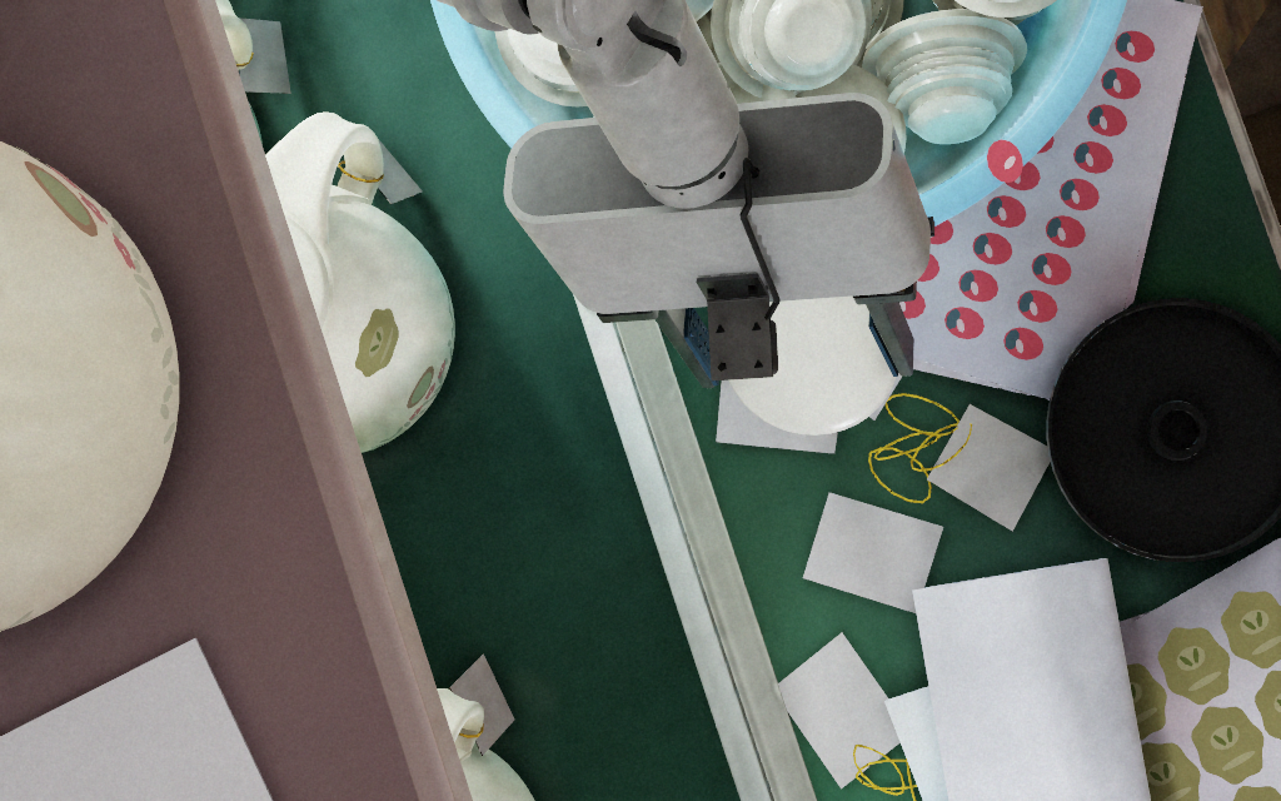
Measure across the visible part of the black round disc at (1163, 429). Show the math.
True span ≈ 13.9 cm
Edge pixels: (1163, 299), (1163, 560)
Span in pixels = 560 - 299 = 261 px
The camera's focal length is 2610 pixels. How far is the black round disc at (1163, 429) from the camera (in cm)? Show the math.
Distance from the camera = focal length * true span / span in pixels = 2610 * 13.9 / 261 = 139.0 cm
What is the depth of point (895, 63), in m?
1.35
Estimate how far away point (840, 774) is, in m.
1.40
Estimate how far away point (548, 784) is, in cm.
142.1
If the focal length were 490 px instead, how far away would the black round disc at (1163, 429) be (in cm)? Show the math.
Distance from the camera = focal length * true span / span in pixels = 490 * 13.9 / 261 = 26.1 cm
